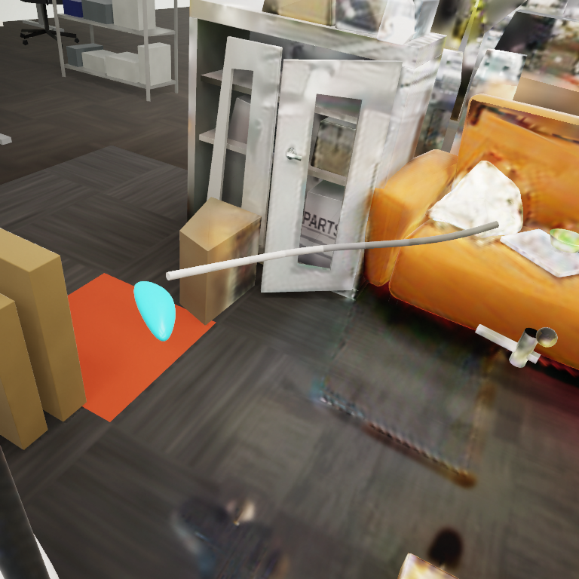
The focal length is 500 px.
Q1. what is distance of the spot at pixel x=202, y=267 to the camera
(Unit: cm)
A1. I'd say 36.0cm.

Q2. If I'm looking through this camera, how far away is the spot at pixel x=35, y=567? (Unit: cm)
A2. Somewhere near 38.1cm.

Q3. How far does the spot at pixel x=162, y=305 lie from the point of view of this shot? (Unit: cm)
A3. Roughly 126.4cm.

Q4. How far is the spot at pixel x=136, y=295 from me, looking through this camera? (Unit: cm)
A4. It's roughly 128.6cm from the lens.

